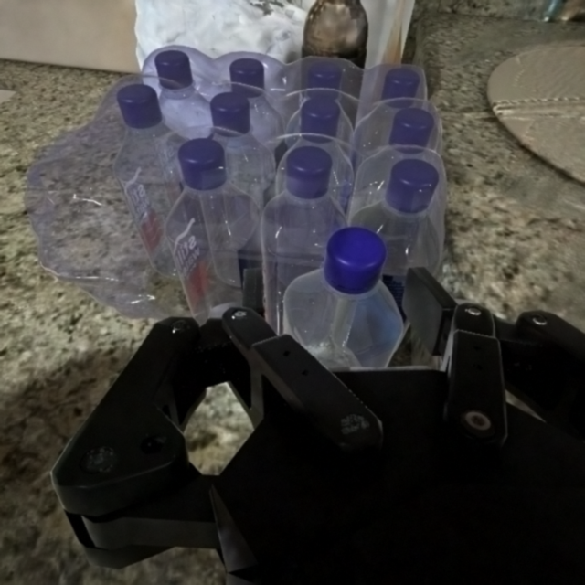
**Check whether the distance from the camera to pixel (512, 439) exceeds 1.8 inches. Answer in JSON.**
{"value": true}

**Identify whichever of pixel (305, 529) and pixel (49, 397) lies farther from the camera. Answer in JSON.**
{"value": "pixel (49, 397)"}

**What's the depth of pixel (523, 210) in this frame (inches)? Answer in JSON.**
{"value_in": 11.6}

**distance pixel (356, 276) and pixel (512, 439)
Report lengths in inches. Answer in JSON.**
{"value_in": 4.0}

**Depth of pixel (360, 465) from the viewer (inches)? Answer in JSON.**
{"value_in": 2.8}

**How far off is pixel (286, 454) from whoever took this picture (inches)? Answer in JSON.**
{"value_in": 3.0}

